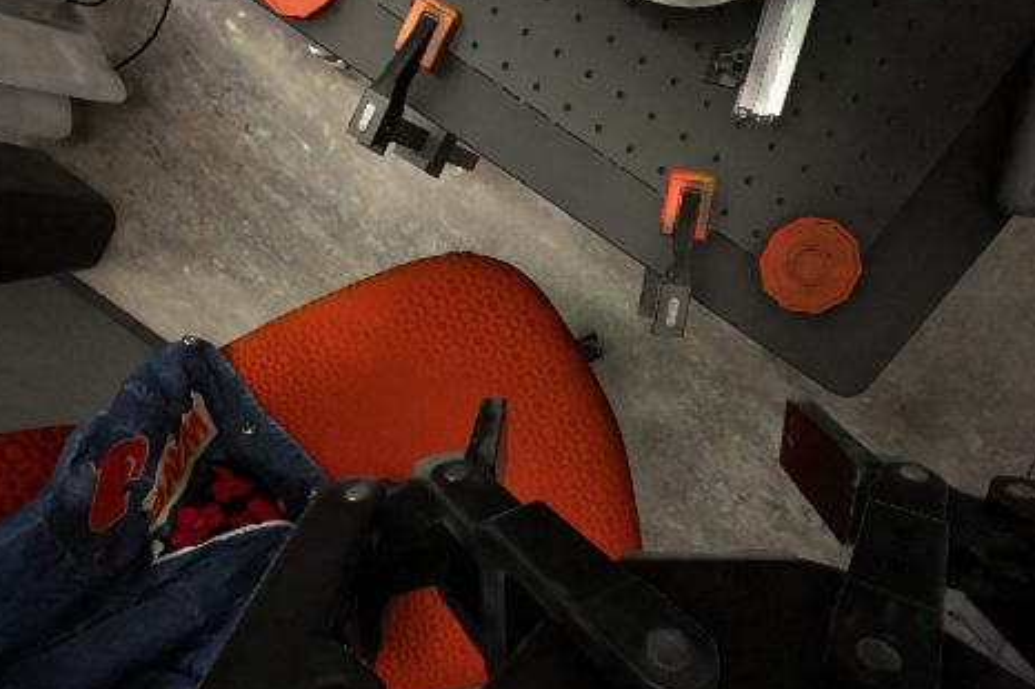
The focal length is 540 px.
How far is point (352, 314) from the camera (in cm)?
59.7
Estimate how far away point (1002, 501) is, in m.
0.10
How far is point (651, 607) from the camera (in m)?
0.07
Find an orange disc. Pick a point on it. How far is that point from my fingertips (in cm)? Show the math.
Where the fingertips would meet: at (638, 414), depth ≈ 16.8 cm
Orange disc: at (825, 272), depth ≈ 35.2 cm
Forward = object depth - fingertip depth = 35.2 - 16.8 = 18.4 cm
Right of the fingertips ≈ 14.9 cm
Down from the fingertips ≈ -5.5 cm
Total distance = sqrt(forward^2 + right^2 + down^2) = sqrt(18.4^2 + 14.9^2 + (-5.5)^2) = 24.3 cm
